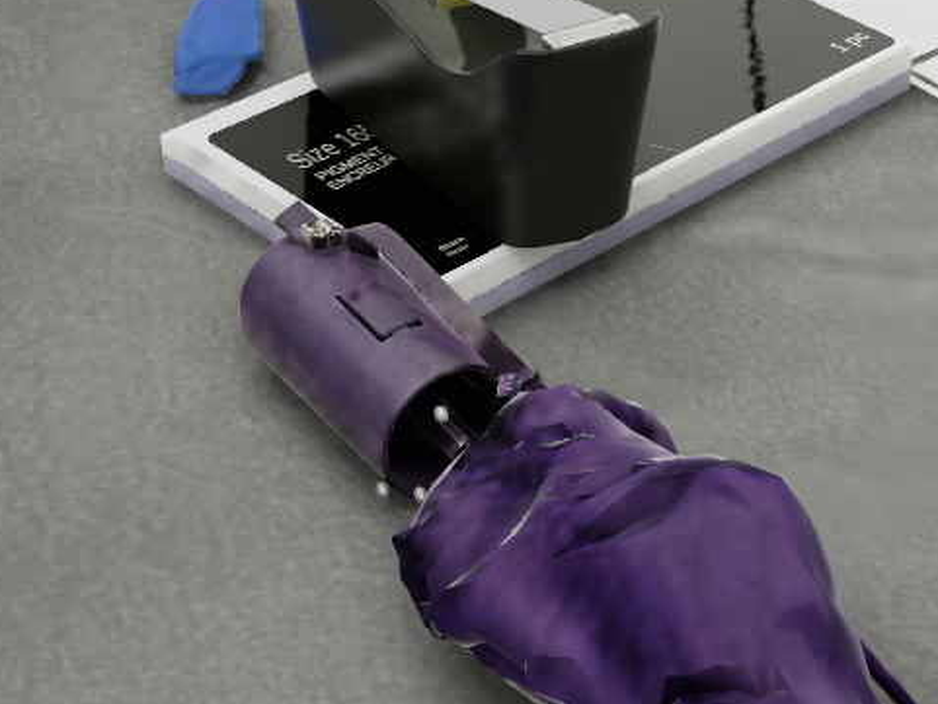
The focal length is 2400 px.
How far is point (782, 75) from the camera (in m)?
0.712
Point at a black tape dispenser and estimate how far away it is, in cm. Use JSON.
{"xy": [429, 78], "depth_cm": 63.1}
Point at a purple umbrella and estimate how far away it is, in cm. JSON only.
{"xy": [667, 609], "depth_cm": 46.3}
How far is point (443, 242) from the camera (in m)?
0.633
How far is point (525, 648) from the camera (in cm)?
47.1
